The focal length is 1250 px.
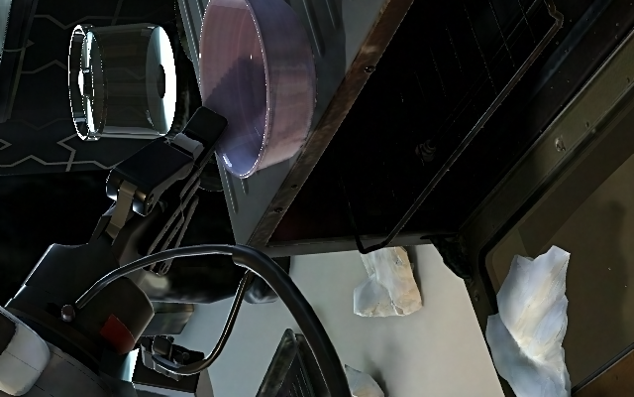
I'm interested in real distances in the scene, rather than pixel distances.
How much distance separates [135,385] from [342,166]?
1.235 ft

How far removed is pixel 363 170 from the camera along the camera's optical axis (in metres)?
0.990

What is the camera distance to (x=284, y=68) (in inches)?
27.79

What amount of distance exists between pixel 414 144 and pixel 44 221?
1.860ft

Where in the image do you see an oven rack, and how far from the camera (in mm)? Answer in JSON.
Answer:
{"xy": [548, 2], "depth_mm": 696}

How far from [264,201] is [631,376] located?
27.5cm

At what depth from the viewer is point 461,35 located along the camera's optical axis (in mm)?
978

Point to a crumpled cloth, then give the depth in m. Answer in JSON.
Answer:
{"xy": [528, 346], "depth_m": 0.861}

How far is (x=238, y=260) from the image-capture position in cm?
57.1

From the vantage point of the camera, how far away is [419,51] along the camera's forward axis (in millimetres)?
1035

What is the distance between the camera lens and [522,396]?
880 mm

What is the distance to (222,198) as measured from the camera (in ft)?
4.973

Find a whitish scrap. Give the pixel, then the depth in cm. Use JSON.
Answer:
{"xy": [393, 266], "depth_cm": 122.2}

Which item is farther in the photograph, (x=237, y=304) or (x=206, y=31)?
(x=206, y=31)

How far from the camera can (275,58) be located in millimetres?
703

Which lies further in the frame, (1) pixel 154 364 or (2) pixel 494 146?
(2) pixel 494 146

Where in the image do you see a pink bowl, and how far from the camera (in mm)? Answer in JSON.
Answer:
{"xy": [257, 100], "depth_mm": 803}

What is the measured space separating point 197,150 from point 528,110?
0.841 ft

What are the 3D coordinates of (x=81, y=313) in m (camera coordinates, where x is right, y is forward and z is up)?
(-0.133, 0.707, -0.065)

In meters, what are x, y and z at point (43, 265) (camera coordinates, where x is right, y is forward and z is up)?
(-0.160, 0.728, -0.039)

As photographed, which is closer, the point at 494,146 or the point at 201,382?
the point at 201,382
